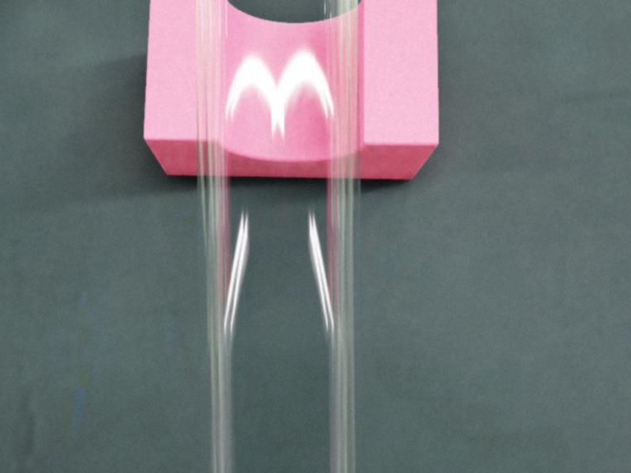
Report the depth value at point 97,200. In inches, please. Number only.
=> 9.0
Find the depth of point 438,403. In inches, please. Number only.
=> 8.8
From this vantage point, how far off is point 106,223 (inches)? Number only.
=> 8.9
